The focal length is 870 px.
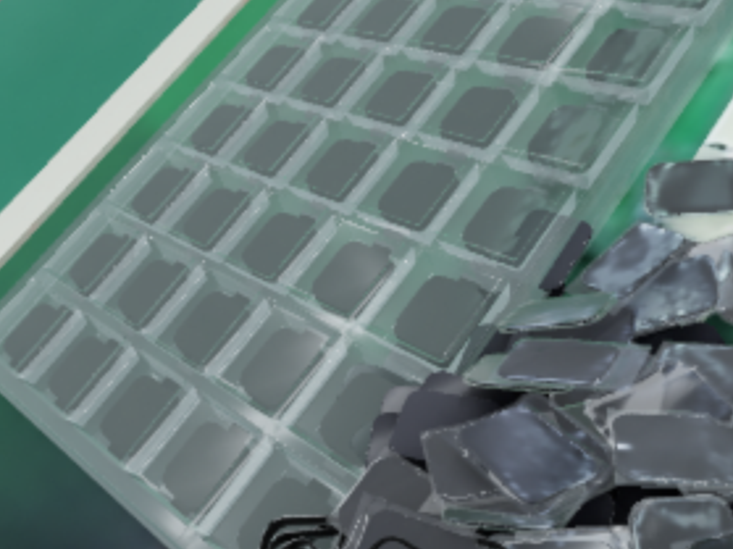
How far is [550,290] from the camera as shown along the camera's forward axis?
411mm

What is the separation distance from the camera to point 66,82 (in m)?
0.708

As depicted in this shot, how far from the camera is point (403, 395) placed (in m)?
0.390

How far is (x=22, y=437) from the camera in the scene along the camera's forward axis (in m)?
0.487

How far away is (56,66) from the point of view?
0.732 metres

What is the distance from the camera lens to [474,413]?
1.184 ft
